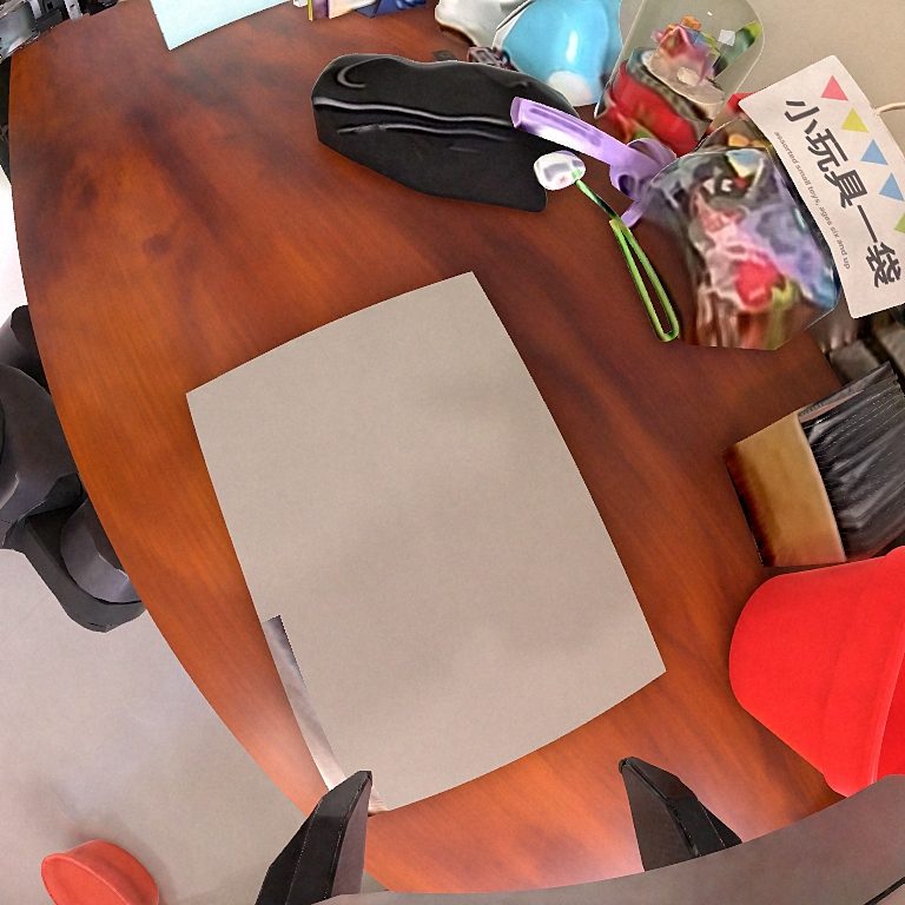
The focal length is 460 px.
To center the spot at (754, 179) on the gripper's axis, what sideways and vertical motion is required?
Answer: The sideways and vertical offset from the gripper's axis to the spot at (754, 179) is 6.1 inches right and 8.9 inches up.
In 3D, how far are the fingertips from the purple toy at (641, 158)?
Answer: The fingertips are 13.3 inches from the purple toy at (641, 158).
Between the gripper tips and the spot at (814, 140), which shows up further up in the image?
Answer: In the image, the spot at (814, 140) appears further up.
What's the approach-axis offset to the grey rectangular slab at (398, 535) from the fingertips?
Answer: Roughly 4.1 inches.
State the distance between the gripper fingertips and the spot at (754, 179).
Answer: approx 11.7 inches
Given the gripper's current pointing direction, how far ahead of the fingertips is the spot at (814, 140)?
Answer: 3.7 inches or so.
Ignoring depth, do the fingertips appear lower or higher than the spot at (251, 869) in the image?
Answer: In the image, the fingertips appear higher than the spot at (251, 869).
